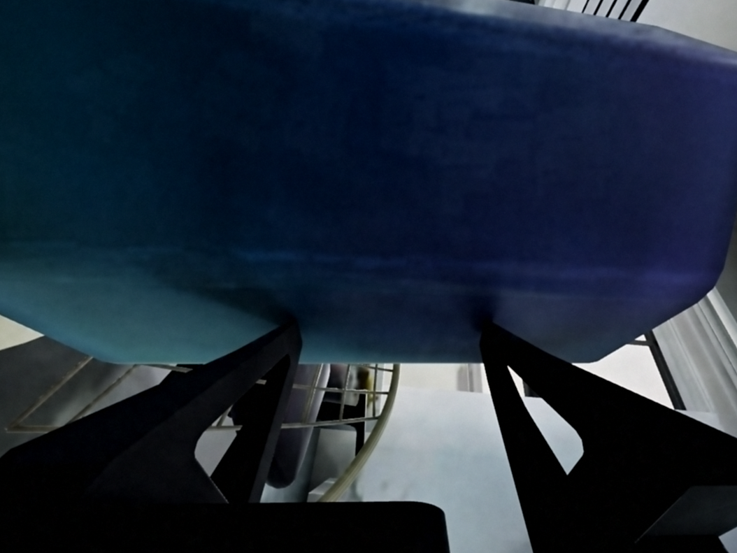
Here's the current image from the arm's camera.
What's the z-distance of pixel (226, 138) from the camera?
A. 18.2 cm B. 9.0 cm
B
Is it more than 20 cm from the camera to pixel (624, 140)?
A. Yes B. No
B
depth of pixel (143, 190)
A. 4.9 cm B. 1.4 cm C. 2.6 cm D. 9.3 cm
D
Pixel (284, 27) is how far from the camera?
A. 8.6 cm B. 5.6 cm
A
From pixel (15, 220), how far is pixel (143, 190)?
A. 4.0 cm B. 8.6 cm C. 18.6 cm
A
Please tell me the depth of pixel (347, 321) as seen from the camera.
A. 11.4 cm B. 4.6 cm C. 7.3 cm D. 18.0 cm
A
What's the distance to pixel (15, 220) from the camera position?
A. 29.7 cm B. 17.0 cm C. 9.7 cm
C
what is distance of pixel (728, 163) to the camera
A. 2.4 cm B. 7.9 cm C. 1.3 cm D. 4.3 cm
B
